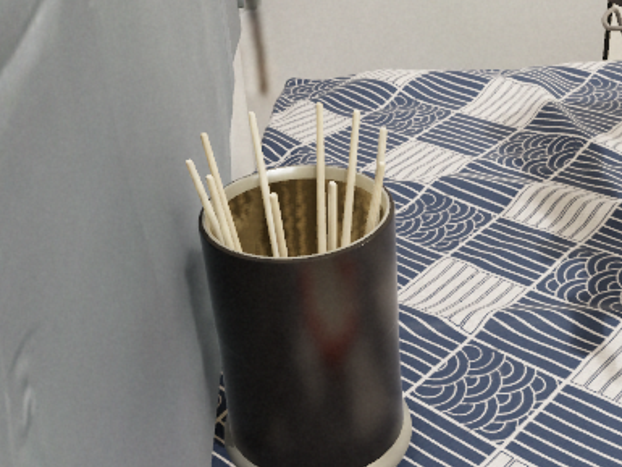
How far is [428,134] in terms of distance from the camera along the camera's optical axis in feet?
3.157

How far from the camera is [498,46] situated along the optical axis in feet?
4.378

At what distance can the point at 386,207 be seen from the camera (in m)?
0.514

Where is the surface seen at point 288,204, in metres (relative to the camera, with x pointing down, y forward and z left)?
(-0.017, 0.575, 0.014)

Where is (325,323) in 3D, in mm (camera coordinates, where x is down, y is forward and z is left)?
(47, 497, -8)

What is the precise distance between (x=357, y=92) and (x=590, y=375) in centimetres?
50.1

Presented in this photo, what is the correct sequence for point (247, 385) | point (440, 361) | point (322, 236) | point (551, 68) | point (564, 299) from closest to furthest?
point (247, 385), point (322, 236), point (440, 361), point (564, 299), point (551, 68)

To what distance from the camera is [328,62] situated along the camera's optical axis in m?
1.340

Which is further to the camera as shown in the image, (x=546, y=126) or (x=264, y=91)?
(x=264, y=91)

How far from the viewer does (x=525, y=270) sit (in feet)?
2.439

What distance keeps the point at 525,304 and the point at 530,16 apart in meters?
0.714

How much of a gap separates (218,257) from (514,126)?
1.773ft

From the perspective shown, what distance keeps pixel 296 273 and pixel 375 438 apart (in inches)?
5.18

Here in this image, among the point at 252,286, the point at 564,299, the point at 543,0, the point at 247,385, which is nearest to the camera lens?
the point at 252,286

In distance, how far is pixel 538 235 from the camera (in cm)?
78.4

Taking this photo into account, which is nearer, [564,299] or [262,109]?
[564,299]

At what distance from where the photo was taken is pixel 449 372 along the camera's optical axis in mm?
646

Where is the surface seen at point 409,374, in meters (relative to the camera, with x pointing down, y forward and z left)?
(0.095, 0.647, -0.067)

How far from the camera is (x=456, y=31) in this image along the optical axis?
4.338 feet

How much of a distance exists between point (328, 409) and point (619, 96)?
614mm

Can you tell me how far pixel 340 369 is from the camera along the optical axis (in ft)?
1.691

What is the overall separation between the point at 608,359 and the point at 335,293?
0.814ft

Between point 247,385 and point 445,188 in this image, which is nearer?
point 247,385
